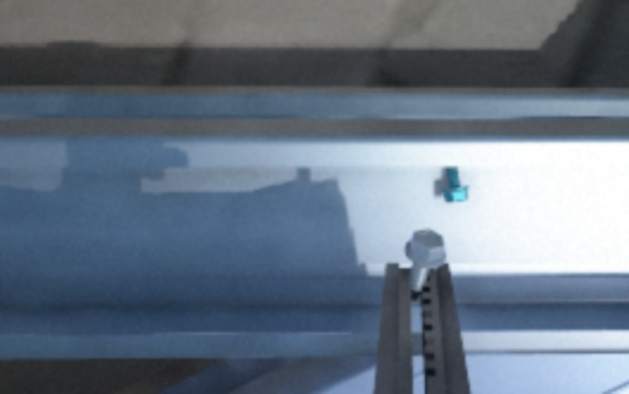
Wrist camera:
Estimate the camera's range to pixel (259, 342). Use m. Just the number.

0.190

How far is pixel (587, 224) located from pixel (262, 245)? Use m. Just the number.

0.122

distance camera pixel (226, 383)
Use m. Just the number.

0.329

Compute the depth of pixel (506, 380) in camera coordinates. Use m. Just the number.

0.224

From pixel (245, 371), how far is pixel (259, 342)? Use m. Just the number.

0.144

delta depth pixel (245, 371) vs pixel (587, 224)? Use m. Just the number.

0.128

Tell me how far into the scene pixel (262, 245) sits, measured from the camera. Use m. Just the number.

0.216

